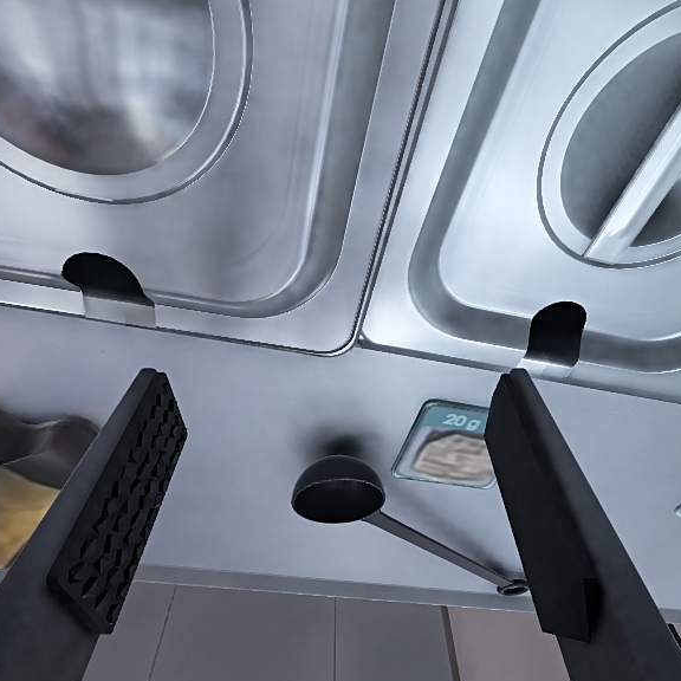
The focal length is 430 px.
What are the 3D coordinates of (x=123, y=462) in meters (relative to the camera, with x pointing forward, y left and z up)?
(0.089, 0.044, -0.025)

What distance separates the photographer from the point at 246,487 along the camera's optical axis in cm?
21.3

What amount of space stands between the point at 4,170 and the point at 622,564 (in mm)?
156

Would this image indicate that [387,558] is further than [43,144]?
Yes

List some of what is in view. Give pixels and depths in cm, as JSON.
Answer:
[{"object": "black long handled spoon", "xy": [341, 493], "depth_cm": 20.3}, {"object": "steel pan", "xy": [114, 280], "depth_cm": 15.0}]

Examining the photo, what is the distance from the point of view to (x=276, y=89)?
0.318ft

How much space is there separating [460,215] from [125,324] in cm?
11.9

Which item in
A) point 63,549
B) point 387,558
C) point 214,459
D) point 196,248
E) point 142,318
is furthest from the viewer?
point 387,558

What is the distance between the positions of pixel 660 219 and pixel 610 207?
1.8cm

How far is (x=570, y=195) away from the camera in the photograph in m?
0.136

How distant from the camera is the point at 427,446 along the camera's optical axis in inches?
7.52

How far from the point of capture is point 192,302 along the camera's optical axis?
0.134m

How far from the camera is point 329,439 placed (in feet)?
0.626

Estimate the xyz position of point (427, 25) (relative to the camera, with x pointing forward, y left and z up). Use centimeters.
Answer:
(9.7, -2.0, 7.2)

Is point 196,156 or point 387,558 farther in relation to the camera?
point 387,558

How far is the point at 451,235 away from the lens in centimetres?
14.2

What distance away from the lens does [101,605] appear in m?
0.080

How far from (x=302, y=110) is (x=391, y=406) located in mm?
117
